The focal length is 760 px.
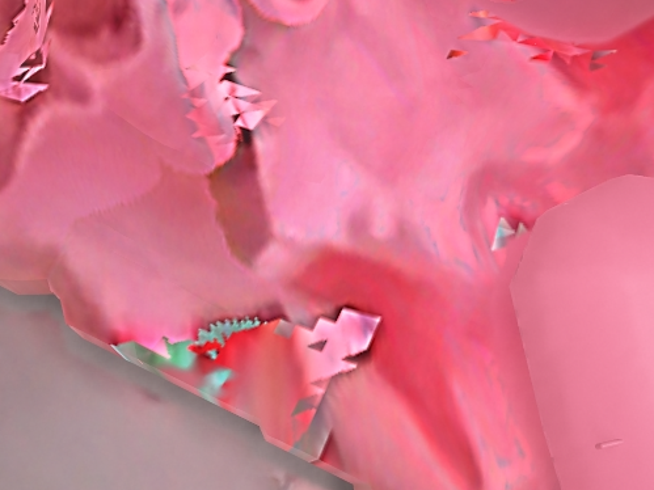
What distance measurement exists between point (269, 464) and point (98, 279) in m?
0.06

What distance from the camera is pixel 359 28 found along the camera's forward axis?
192mm

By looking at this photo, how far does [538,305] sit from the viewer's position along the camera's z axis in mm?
157

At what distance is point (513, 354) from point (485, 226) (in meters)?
0.04

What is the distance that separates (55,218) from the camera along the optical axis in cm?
18.4

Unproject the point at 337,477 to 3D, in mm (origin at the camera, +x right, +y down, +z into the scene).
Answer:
(3, 58, 192)

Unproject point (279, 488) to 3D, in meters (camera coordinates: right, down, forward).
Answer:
(-0.011, 0.060, 0.190)

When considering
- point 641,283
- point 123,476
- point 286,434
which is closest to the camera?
point 641,283

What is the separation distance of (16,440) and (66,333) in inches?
1.08

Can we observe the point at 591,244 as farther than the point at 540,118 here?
No

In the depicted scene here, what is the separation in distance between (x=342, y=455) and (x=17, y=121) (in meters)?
0.10

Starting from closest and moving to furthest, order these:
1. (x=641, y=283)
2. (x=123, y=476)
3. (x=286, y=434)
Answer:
(x=641, y=283), (x=286, y=434), (x=123, y=476)

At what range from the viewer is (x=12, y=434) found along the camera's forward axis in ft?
0.62

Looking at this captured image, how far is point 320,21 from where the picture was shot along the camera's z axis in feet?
0.60

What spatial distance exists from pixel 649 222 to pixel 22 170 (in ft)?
0.44

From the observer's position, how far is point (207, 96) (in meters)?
0.18

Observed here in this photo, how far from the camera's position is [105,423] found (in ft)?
0.63

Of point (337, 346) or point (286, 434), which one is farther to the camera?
point (337, 346)

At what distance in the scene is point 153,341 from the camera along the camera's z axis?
18.2 centimetres

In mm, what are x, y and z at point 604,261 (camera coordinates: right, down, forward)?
(55, 3, 149)

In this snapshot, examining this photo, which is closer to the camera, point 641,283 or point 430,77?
point 641,283

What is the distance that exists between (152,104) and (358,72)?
0.171 ft

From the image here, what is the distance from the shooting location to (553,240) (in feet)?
0.52
